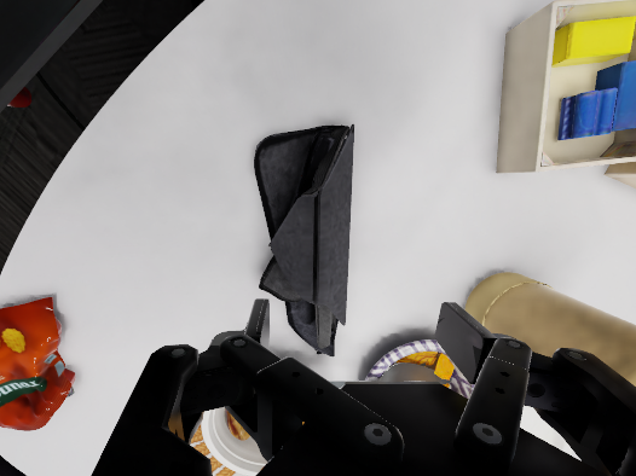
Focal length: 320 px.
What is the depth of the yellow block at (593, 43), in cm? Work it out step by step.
Physical span ≈ 3.9 cm
Opposite edges: (591, 20), (595, 62)
Apparent span = sqrt((595 - 591)^2 + (62 - 20)^2) = 42 px
Distance from the camera = focal length * physical span / apparent span = 320 * 3.9 / 42 = 29.7 cm
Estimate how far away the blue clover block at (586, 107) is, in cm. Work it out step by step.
Physical span ≈ 4.1 cm
Opposite edges: (584, 92), (590, 136)
Apparent span = sqrt((590 - 584)^2 + (136 - 92)^2) = 44 px
Distance from the camera = focal length * physical span / apparent span = 320 * 4.1 / 44 = 29.8 cm
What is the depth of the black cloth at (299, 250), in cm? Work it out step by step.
Physical span ≈ 22.6 cm
Opposite edges: (296, 333), (304, 129)
Apparent span = sqrt((304 - 296)^2 + (333 - 129)^2) = 204 px
Distance from the camera = focal length * physical span / apparent span = 320 * 22.6 / 204 = 35.5 cm
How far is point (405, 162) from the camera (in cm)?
34.8
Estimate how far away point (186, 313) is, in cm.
38.6
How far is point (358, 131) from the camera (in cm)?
33.6
